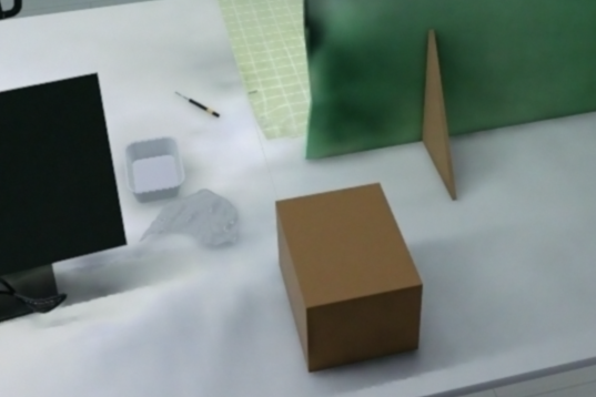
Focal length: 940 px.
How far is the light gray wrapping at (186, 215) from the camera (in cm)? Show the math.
True span: about 16.4 cm
Opposite edges: (158, 214), (238, 218)
Apparent span = sqrt((238 - 158)^2 + (218 - 214)^2) = 80 px
Depth = focal length * true span / apparent span = 940 * 16.4 / 80 = 192.7 cm
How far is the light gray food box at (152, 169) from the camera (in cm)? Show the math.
True span: about 12.0 cm
Opposite edges: (125, 174), (183, 164)
Apparent span = sqrt((183 - 125)^2 + (174 - 164)^2) = 59 px
Depth = focal length * true span / apparent span = 940 * 12.0 / 59 = 191.2 cm
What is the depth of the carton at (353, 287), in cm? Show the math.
True span: about 30.7 cm
Opposite edges: (332, 190), (369, 359)
Apparent span = sqrt((369 - 332)^2 + (359 - 190)^2) = 173 px
Depth = focal length * true span / apparent span = 940 * 30.7 / 173 = 166.8 cm
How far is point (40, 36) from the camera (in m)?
2.48
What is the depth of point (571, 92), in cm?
216.0
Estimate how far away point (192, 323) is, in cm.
171.6
